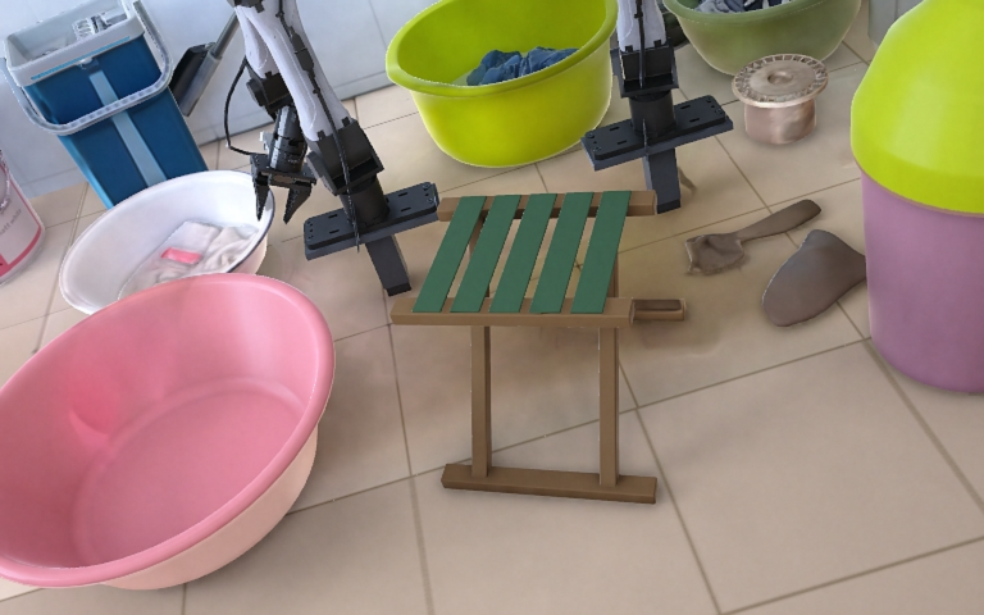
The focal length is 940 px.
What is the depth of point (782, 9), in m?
1.52
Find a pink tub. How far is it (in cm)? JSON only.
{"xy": [197, 397], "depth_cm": 140.5}
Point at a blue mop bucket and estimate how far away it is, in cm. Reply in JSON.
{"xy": [136, 106], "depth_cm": 162.0}
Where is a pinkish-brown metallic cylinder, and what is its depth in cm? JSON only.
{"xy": [787, 112], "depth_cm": 148.1}
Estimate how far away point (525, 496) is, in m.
1.14
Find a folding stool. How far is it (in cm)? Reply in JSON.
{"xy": [601, 295], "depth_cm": 96.6}
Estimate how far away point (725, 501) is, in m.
1.07
